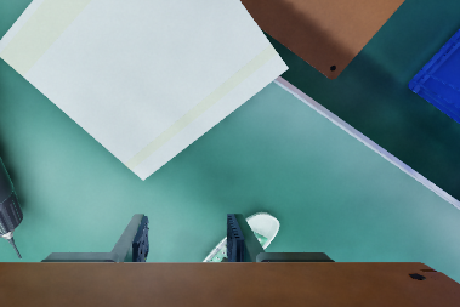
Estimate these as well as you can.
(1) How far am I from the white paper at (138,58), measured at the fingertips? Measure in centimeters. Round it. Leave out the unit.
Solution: 11
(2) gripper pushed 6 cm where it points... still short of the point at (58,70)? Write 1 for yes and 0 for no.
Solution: 0
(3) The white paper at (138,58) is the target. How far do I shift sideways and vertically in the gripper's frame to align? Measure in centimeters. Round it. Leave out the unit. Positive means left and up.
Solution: [3, 10]
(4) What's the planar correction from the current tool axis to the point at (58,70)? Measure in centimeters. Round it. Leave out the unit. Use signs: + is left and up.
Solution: [8, 9]
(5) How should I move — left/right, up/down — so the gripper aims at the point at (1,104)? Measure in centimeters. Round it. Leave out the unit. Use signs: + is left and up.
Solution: [12, 7]
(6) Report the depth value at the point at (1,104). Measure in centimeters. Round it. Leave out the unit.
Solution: 22
